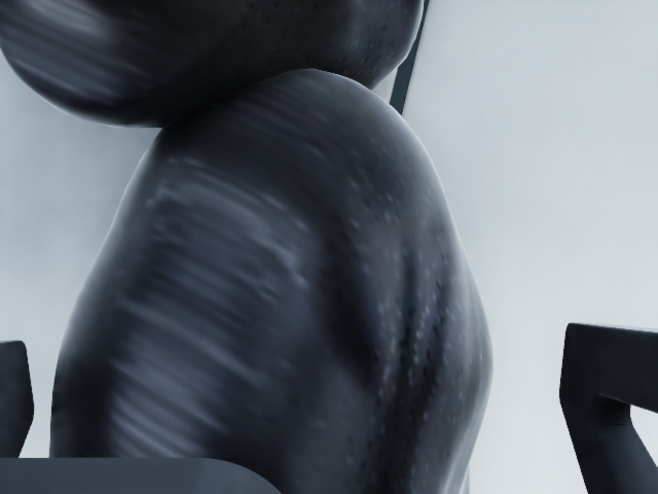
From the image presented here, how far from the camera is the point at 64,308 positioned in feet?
0.598

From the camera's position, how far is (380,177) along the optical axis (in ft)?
0.372

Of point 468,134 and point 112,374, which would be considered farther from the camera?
point 468,134

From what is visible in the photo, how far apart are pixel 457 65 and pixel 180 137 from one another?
0.091 m

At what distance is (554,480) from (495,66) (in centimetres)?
10.3

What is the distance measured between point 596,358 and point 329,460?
0.042 metres

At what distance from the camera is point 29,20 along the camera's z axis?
11.6cm

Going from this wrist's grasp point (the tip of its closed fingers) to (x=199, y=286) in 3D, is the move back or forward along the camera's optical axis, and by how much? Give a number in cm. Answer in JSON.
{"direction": "back", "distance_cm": 2.5}

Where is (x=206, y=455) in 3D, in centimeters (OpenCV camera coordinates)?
(-1.5, 2.6, 9.1)

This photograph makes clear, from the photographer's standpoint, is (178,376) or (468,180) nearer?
(178,376)

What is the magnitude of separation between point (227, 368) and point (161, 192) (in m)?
0.031

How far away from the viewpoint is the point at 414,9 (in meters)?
0.141

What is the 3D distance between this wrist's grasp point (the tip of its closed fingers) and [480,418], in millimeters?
33

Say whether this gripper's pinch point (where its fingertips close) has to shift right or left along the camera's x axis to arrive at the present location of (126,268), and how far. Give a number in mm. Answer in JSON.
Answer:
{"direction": "left", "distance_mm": 23}

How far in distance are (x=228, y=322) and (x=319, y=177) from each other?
26 millimetres

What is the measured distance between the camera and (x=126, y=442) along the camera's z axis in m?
0.094

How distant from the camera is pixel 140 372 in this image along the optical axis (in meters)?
0.096

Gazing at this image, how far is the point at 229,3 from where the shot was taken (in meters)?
0.109

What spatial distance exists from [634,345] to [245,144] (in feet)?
0.200

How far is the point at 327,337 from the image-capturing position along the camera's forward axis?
0.322 feet

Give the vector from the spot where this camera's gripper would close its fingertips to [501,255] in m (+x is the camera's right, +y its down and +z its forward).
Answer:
(0.048, -0.018, 0.059)

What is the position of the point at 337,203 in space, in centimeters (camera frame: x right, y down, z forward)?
(0.1, -0.6, 10.8)

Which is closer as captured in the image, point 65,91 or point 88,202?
point 65,91

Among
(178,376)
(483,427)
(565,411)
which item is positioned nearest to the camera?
(178,376)

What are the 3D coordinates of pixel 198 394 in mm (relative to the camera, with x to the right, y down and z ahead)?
(-16, 18, 93)

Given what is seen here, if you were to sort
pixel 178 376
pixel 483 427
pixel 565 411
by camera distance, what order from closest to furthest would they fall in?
pixel 178 376 < pixel 565 411 < pixel 483 427

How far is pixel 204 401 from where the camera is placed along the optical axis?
92mm
